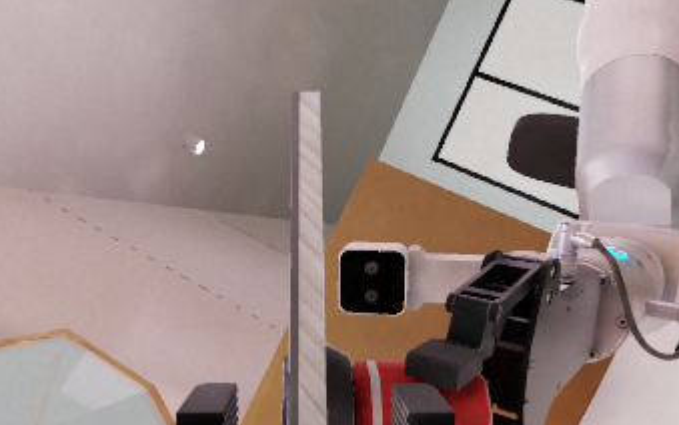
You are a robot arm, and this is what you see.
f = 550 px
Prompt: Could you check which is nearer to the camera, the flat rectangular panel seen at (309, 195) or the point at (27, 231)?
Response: The flat rectangular panel seen at (309, 195)

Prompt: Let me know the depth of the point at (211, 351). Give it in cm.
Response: 140.1 centimeters

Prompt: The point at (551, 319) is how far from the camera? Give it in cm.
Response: 22.0 centimeters

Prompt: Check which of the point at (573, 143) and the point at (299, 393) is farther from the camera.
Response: The point at (573, 143)

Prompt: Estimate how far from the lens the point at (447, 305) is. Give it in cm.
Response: 19.1 centimeters

